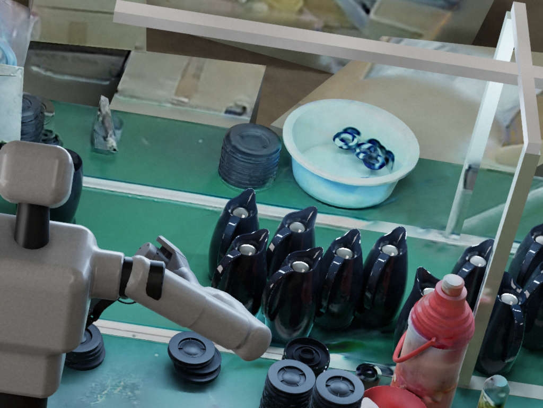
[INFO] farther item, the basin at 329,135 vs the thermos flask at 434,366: the basin
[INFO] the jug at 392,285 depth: 442 cm
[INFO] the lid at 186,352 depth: 425 cm
